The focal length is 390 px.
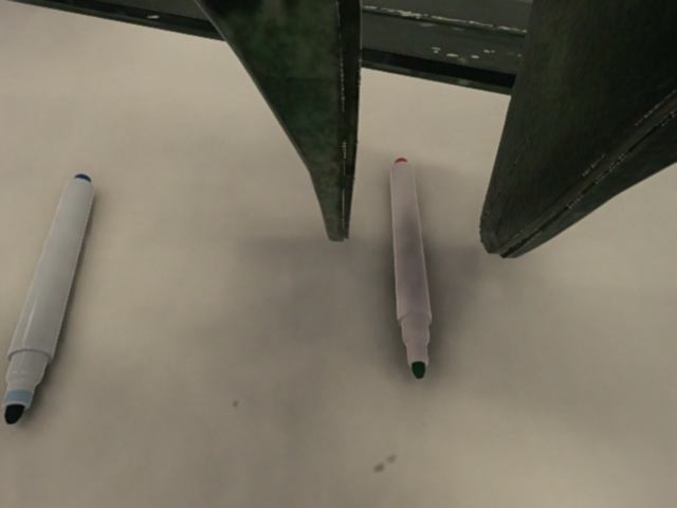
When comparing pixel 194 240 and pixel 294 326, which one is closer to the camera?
pixel 294 326

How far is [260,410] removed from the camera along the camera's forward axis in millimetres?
94

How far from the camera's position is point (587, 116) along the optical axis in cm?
7.0

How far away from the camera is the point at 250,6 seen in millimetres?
43

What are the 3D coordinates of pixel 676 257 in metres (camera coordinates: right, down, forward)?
(0.113, 0.001, 0.131)

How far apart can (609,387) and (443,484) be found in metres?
0.052

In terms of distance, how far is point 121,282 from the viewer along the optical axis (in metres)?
0.119

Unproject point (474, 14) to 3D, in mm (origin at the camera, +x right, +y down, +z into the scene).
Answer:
(101, -177, 289)

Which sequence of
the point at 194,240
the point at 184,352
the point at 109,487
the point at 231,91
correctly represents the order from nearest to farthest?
1. the point at 109,487
2. the point at 184,352
3. the point at 194,240
4. the point at 231,91

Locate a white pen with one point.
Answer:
(417, 313)

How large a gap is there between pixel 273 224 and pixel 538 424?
98 mm

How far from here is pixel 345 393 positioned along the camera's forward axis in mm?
98

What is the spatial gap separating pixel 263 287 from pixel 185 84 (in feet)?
0.479

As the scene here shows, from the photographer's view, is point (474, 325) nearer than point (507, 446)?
No

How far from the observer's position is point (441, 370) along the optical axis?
0.335 feet

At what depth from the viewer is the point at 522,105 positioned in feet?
0.316

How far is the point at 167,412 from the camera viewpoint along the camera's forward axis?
0.307 feet

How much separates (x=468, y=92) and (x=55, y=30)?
264 millimetres
